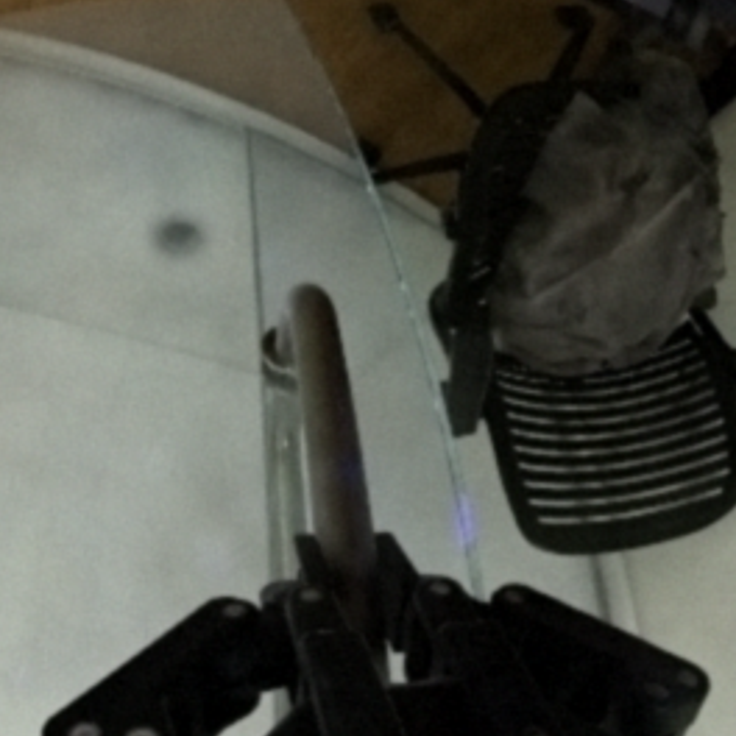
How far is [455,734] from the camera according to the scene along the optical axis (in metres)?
0.075

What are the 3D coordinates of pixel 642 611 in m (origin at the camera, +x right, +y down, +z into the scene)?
(0.540, 0.405, 0.862)

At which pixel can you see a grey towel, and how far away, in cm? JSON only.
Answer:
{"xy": [572, 285], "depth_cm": 75.9}

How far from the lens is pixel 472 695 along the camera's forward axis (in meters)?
0.079

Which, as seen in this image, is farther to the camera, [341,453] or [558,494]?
[558,494]

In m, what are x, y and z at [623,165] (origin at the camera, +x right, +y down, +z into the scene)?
(0.333, -0.269, 0.625)

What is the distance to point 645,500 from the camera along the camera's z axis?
31.37 inches

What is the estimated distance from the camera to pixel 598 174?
63.0cm

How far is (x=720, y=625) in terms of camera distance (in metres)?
0.737

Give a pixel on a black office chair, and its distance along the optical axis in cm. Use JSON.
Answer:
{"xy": [469, 358], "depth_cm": 65.3}

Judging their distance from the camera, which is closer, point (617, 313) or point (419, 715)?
point (419, 715)

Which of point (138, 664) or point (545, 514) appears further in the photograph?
point (545, 514)

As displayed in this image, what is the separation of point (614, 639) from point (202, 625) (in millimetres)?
91

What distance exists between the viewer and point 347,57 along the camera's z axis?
3.289ft

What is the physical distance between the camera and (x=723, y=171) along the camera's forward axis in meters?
0.988

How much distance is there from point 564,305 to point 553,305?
21 millimetres

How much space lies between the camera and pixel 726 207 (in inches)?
38.21

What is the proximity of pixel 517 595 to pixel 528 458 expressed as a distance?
69.2 cm

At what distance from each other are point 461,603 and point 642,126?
0.715 m
